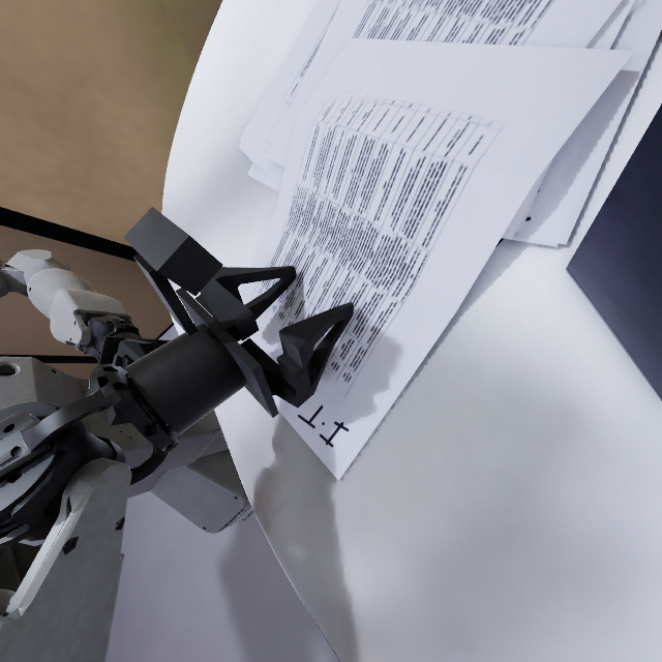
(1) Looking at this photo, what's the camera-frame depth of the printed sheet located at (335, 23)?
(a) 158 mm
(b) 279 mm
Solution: (b) 279 mm
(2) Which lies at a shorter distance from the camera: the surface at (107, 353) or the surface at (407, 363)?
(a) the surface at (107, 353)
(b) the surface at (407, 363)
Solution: (b) the surface at (407, 363)
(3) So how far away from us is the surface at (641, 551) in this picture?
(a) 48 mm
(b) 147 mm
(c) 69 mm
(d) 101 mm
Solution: (b) 147 mm
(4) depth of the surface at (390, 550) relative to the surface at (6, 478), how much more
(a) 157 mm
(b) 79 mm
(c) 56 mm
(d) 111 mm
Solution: (b) 79 mm
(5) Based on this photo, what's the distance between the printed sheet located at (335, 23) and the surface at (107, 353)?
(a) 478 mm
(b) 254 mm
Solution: (a) 478 mm
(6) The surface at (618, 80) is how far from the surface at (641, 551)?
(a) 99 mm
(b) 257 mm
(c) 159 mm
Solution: (b) 257 mm
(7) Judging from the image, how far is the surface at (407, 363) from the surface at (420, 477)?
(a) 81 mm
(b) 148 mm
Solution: (a) 81 mm
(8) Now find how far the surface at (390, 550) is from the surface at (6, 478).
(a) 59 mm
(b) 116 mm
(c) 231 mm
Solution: (c) 231 mm
